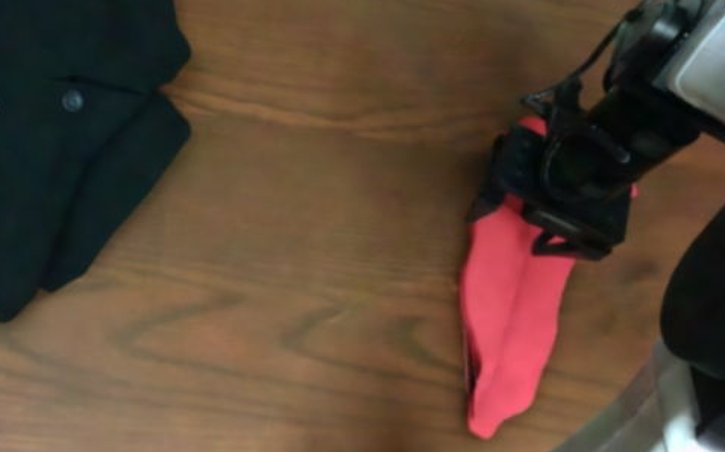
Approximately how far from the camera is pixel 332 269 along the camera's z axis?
0.648 metres

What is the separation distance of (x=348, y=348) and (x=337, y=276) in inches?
2.45

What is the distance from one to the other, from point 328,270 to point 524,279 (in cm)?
18.2

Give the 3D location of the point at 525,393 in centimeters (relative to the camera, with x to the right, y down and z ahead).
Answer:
(12.7, 13.4, 65.6)

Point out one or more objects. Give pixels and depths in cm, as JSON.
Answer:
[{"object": "black cloth", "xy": [55, 102], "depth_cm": 49.3}]

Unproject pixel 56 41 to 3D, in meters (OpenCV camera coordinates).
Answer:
(-0.239, -0.143, 0.511)

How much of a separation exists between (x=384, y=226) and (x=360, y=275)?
0.058m

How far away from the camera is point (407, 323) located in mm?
654

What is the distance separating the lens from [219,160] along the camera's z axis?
2.135 ft

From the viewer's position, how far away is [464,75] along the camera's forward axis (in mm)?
810

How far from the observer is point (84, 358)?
1.754 feet

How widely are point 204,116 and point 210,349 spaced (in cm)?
22.4

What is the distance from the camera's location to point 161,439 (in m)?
0.535

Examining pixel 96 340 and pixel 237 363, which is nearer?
pixel 96 340

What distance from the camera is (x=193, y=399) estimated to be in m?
0.556

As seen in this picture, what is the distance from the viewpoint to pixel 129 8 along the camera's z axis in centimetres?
59.8
